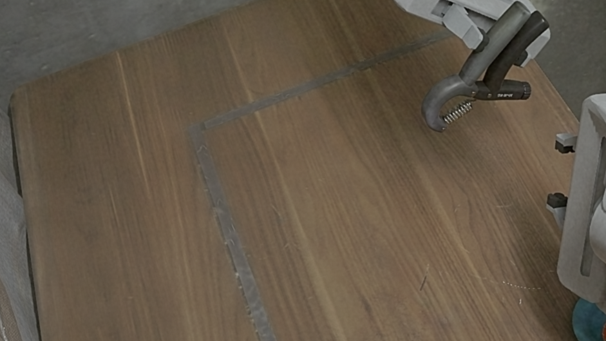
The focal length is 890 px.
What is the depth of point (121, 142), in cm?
128.8
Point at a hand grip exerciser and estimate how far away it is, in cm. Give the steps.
Location: (500, 44)
Opposite edges: (442, 132), (547, 22)
Size in the image = sqrt((547 - 442)^2 + (132 - 22)^2) = 152 px
Actual size ≈ 15.4 cm
Depth = focal length * actual size / size in the image = 890 * 15.4 / 152 = 90.2 cm
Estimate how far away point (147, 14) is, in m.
1.393
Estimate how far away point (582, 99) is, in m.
1.894
